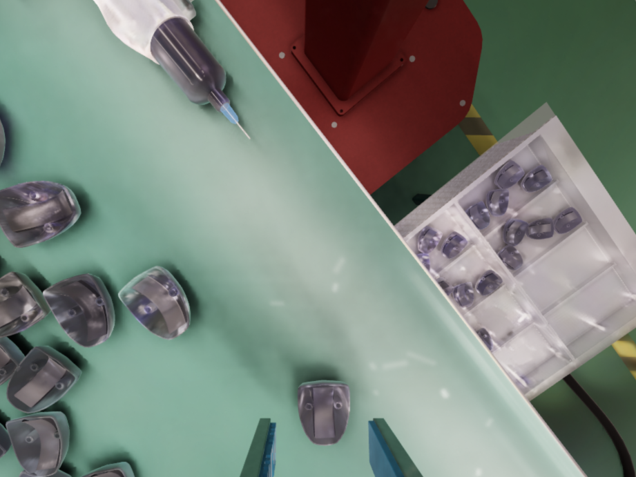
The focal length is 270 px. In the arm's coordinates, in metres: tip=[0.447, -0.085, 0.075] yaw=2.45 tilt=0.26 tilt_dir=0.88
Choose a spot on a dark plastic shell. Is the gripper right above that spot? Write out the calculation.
Dark plastic shell: pixel (315, 408)
Where the gripper would land: (317, 393)
Gap right in the picture ~ 0.000 m
Gap up in the picture ~ -0.013 m
Picture right, in the arm's axes = (cos(yaw), sin(yaw)) = (cos(2.45), sin(2.45)) = (-0.770, 0.638)
Picture up, in the arm's axes = (-sin(yaw), cos(yaw)) = (-0.638, -0.770)
Move = gap right * picture right + gap up * picture up = 0.000 * (-0.770, 0.638) + (-0.013) * (-0.638, -0.770) = (0.008, 0.010) m
Target = tip + move = (0.447, -0.085) + (0.008, 0.010) = (0.455, -0.075) m
Length of the move = sqrt(0.008**2 + 0.010**2) = 0.013 m
Lined up (within 0.02 m)? 0.013 < 0.02, so yes
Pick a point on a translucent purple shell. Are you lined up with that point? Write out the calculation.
Translucent purple shell: pixel (455, 243)
Where the gripper would land: (317, 393)
Gap right in the picture ~ 0.255 m
Gap up in the picture ~ 0.068 m
Picture right, in the arm's axes = (cos(yaw), sin(yaw)) = (cos(2.45), sin(2.45)) = (-0.770, 0.638)
Picture up, in the arm's axes = (-sin(yaw), cos(yaw)) = (-0.638, -0.770)
Move = gap right * picture right + gap up * picture up = 0.255 * (-0.770, 0.638) + 0.068 * (-0.638, -0.770) = (-0.240, 0.110) m
Target = tip + move = (0.447, -0.085) + (-0.240, 0.110) = (0.207, 0.025) m
Length of the move = sqrt((-0.240)**2 + 0.110**2) = 0.264 m
Lined up (within 0.02 m)? 0.264 >= 0.02, so no
